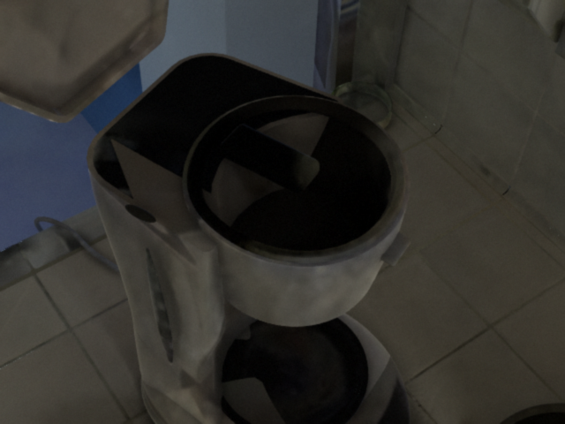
How far from the camera would you say the white coffee maker seen at (293, 231) is?
~26.1 in

Of the point at (354, 267) and the cable seen at (39, 220), which sits deeper in the scene?
the cable seen at (39, 220)

Identify whichever of the point at (546, 377) and the point at (1, 79) lies farther from the camera.
the point at (546, 377)

Please estimate how far the point at (37, 277) lies from the white coffee maker seen at (293, 231).
~13.8 in

Need to know how much deeper the point at (37, 277) is than the point at (144, 365).
~5.4 in

Does the gap between the lens and the point at (86, 297) exceed 59 in? Yes or no?
no

What is the Euclidean distance between the point at (144, 365) and the cable seen at (39, 220)?
~9.5 in

